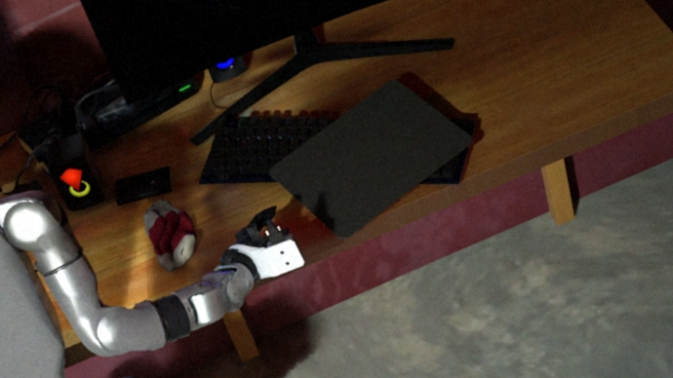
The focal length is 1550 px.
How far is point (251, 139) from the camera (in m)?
2.545
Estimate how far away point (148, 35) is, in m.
2.493
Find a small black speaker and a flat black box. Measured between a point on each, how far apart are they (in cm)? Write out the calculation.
Small black speaker: at (75, 168), depth ≈ 252.4 cm
Flat black box: at (136, 183), depth ≈ 257.4 cm
Difference across the image ≈ 9.6 cm
Depth difference = 257.4 - 252.4 = 5.0 cm
Total distance = √(difference across the image² + depth difference²) = √(9.6² + 5.0²) = 10.8 cm
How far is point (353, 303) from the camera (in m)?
3.310
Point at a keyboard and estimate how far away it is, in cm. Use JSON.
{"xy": [257, 151], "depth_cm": 253.4}
